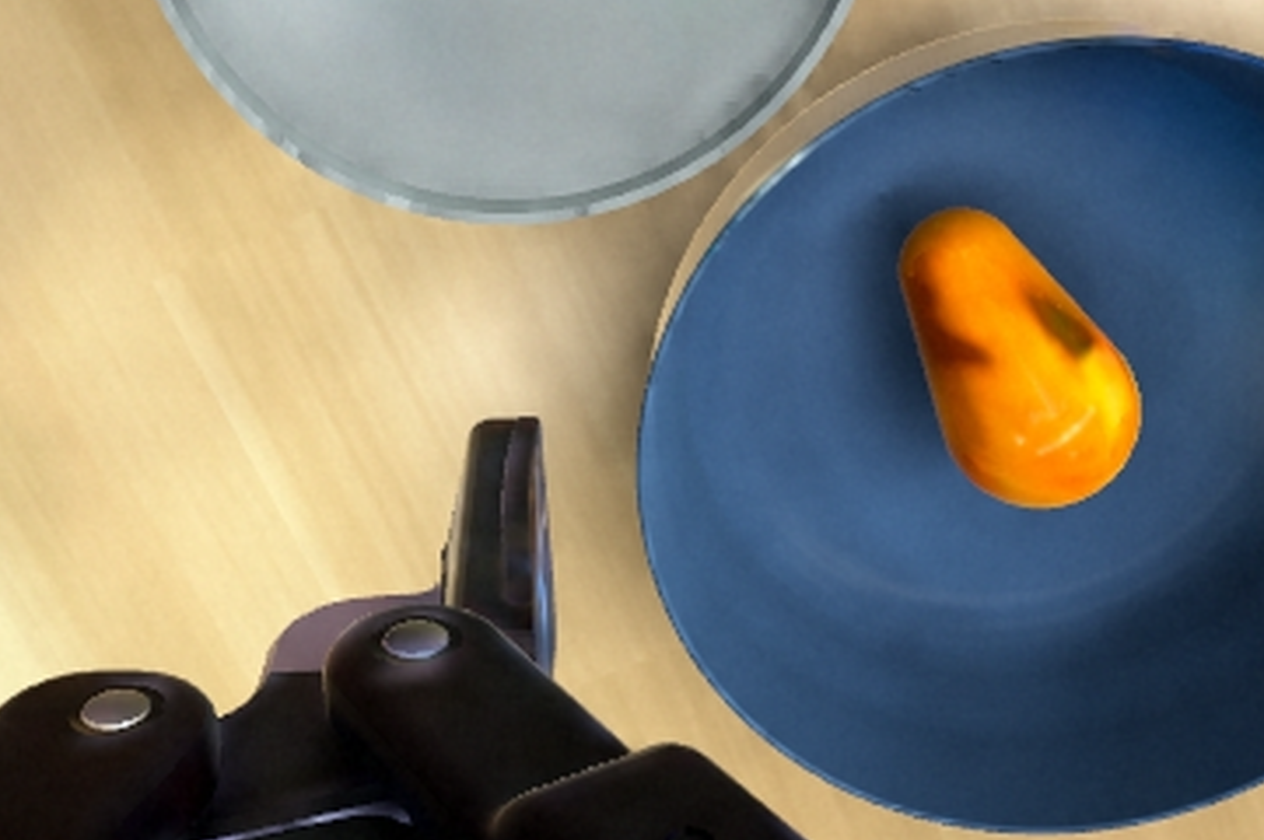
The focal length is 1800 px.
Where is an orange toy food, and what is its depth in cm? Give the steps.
Position in the image: (1045, 411)
Edge pixels: (899, 255), (1106, 484)
Size in the image = √((1106 − 899)² + (484 − 255)²) = 309 px
True size ≈ 4.4 cm
Depth = focal length × true size ÷ size in the image = 1800 × 4.4 ÷ 309 = 25.6 cm
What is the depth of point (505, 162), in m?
0.186
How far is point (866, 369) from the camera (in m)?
0.286
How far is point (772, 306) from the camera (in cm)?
28.3
